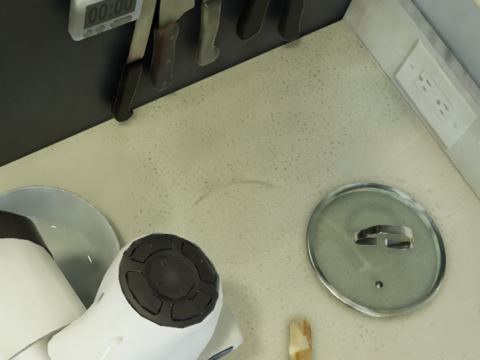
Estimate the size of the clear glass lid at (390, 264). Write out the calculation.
Physical size ≈ 18.0 cm
Edges: (324, 197), (428, 302)
Size in the image = √((428 − 324)² + (302 − 197)²) = 148 px
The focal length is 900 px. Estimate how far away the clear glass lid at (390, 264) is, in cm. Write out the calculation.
Depth = focal length × physical size ÷ size in the image = 900 × 18.0 ÷ 148 = 109.5 cm
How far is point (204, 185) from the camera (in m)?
1.105
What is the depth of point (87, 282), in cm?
102.1
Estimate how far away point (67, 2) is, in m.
0.857
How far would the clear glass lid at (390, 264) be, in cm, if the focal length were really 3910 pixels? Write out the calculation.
Depth = focal length × physical size ÷ size in the image = 3910 × 18.0 ÷ 148 = 475.5 cm
